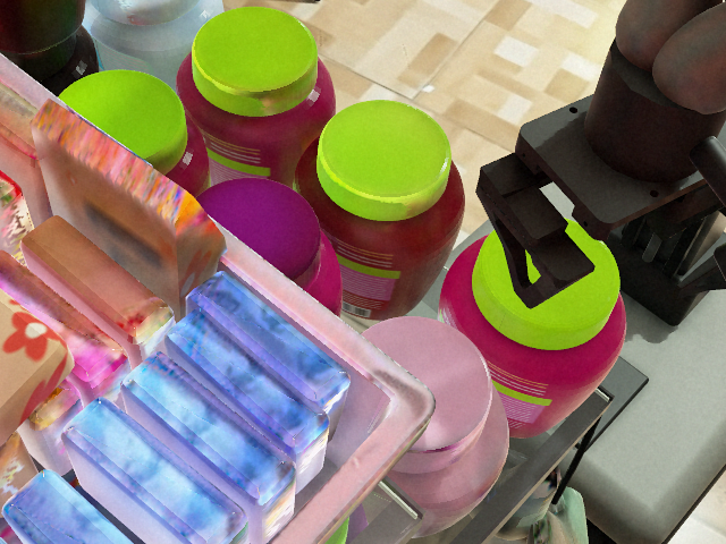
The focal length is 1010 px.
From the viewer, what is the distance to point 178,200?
39.4 centimetres

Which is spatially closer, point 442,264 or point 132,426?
point 132,426

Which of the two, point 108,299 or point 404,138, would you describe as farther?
point 404,138

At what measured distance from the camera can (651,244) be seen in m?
1.320

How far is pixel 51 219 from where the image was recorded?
443mm

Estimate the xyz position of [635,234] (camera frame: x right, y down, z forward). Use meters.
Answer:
(0.360, -0.050, 1.331)

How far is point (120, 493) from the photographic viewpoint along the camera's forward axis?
0.381m

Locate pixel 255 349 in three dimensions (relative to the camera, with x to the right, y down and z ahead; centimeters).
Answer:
(-4.4, 3.2, 41.2)

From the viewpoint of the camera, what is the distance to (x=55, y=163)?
42.9 centimetres

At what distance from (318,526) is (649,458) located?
3.256ft

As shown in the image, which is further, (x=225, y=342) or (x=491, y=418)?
(x=491, y=418)

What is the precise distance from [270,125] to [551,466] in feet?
1.010

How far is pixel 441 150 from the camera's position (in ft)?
2.146

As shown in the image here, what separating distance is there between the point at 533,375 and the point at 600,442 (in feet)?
2.380

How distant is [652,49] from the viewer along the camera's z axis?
1.339 ft

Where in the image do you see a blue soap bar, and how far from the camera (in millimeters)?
[132,452], 382 millimeters

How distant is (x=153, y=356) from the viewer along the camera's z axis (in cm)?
40.8

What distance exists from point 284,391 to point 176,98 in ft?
1.052
